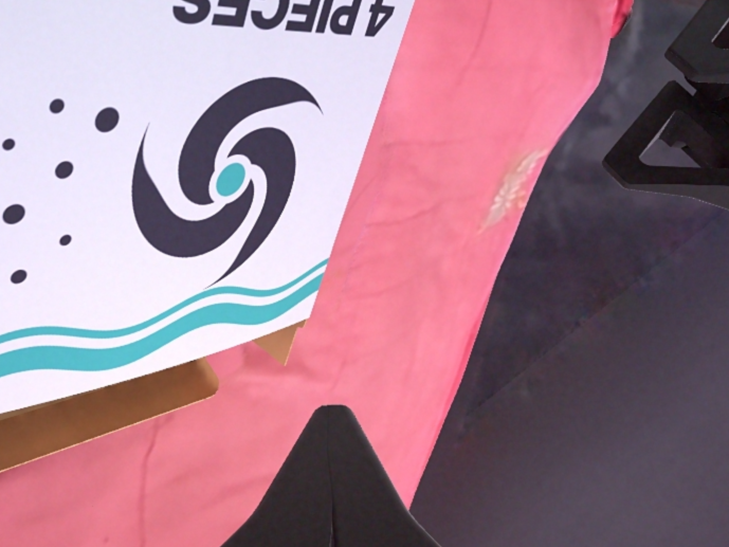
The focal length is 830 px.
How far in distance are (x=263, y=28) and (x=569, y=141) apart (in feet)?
1.52

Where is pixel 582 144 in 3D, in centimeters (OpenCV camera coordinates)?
(17.5, -10.3, 66.6)

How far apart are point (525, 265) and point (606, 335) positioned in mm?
102

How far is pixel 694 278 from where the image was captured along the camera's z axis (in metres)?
0.71

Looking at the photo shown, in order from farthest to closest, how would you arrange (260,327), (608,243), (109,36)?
1. (608,243)
2. (260,327)
3. (109,36)

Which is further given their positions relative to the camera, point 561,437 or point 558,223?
point 561,437

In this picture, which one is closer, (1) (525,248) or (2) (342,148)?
(2) (342,148)

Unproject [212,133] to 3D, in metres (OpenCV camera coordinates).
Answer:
(-0.046, -0.042, 0.251)

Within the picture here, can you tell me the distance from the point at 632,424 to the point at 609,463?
0.05m

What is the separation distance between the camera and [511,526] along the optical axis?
2.734 feet

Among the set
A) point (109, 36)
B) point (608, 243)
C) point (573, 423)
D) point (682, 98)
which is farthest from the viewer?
point (573, 423)

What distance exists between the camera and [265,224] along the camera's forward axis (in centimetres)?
29.4

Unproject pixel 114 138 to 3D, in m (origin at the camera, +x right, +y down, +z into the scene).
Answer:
(-0.067, -0.036, 0.225)

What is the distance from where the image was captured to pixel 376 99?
306mm

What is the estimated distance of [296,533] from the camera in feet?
0.24

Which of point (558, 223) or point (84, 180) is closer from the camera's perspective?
point (84, 180)

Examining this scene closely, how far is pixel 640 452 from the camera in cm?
78.0

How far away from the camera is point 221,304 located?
29.8cm

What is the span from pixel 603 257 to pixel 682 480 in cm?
24.5

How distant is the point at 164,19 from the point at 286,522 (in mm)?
171

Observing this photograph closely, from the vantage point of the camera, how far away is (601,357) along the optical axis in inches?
29.42

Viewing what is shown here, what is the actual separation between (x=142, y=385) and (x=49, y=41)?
20.0 cm

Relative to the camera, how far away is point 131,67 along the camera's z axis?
0.712 feet
